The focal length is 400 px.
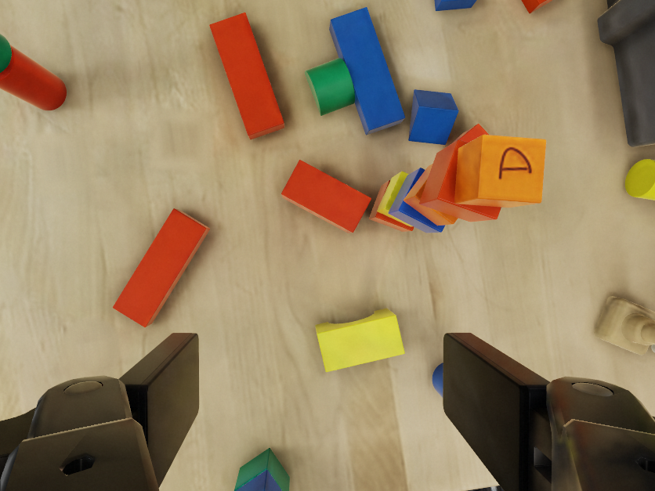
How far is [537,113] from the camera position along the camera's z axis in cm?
33.3

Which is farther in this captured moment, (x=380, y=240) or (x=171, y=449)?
(x=380, y=240)

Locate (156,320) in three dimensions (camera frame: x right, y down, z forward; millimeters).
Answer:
(-138, 60, 313)

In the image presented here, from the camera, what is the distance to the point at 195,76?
0.312 m

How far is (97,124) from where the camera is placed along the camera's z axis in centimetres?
30.6

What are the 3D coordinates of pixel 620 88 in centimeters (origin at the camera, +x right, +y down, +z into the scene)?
(23.2, -12.5, 33.4)

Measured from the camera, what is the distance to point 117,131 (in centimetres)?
30.8

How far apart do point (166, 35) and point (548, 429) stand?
354mm

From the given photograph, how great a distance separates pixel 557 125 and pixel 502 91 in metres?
0.052

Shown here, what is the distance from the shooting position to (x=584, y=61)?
0.335 metres

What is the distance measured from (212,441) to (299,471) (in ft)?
0.243

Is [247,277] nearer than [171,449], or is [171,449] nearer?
[171,449]

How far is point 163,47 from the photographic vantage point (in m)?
0.309

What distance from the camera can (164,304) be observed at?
313mm

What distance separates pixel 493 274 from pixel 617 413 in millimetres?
292

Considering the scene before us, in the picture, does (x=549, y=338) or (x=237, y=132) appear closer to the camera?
(x=237, y=132)

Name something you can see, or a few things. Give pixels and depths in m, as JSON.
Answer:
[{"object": "small blue block", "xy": [438, 120], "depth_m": 0.311}, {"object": "blue plank block", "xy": [378, 110], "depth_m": 0.308}, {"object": "red plank block", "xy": [241, 49], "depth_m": 0.299}]

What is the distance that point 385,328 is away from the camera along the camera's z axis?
0.296m
